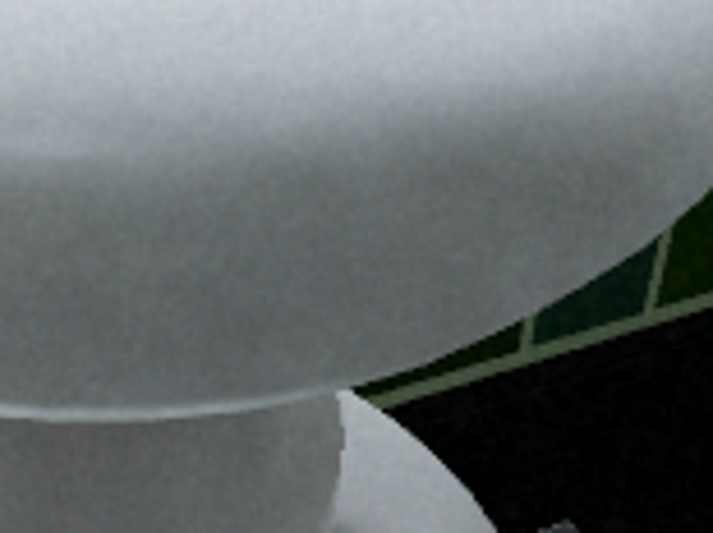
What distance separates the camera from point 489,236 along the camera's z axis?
6.6cm

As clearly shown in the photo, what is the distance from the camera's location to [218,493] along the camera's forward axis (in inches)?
3.63

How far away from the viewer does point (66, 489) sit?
0.089 m

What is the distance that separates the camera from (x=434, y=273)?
6.6 cm

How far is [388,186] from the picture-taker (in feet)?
0.208

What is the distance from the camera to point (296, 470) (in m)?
0.097

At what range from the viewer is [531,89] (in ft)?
0.213

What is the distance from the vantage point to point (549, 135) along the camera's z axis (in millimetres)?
65

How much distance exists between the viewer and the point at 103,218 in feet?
0.203
